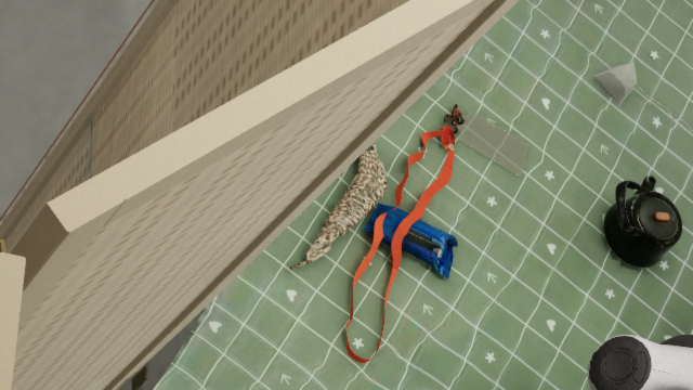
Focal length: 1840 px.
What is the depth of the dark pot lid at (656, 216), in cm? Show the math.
Physical size ≈ 5.9 cm
Edge pixels: (640, 205), (676, 231)
Apparent size = sqrt((676 - 640)^2 + (231 - 205)^2) = 44 px
Depth = focal length * physical size / apparent size = 1840 * 5.9 / 44 = 246.7 cm
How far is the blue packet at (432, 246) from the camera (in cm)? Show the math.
Physical size ≈ 4.7 cm
Edge pixels: (423, 262), (442, 230)
Apparent size = sqrt((442 - 423)^2 + (262 - 230)^2) = 37 px
Depth = focal length * physical size / apparent size = 1840 * 4.7 / 37 = 233.7 cm
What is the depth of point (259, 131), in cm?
103.5
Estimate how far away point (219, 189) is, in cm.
117.1
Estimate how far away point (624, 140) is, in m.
2.46
